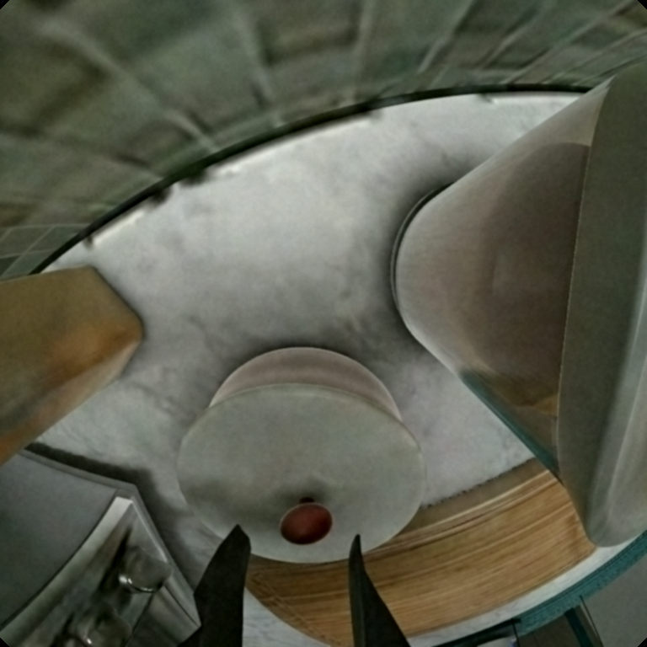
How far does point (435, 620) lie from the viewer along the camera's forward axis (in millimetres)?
242

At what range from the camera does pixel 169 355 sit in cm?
16.6

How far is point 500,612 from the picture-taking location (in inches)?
11.72

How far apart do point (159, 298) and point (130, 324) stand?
0.02 metres

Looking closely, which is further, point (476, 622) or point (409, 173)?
point (476, 622)

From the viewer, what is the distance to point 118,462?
19.0 centimetres

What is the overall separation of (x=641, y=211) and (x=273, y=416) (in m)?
0.11

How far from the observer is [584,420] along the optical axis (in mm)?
28

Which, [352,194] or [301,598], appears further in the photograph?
[301,598]

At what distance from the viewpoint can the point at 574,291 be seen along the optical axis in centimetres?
2.9

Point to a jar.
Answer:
(517, 237)

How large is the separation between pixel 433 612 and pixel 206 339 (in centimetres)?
38.2

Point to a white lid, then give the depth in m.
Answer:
(306, 489), 0.117 m

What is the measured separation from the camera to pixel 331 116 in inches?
5.29

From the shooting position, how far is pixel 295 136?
136 mm

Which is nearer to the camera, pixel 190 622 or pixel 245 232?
pixel 245 232

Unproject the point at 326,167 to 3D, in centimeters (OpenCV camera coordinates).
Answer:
(0.1, -7.7, 14.0)

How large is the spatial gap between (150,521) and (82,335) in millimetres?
168

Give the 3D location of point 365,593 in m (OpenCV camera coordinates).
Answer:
(0.012, 0.079, 0.067)
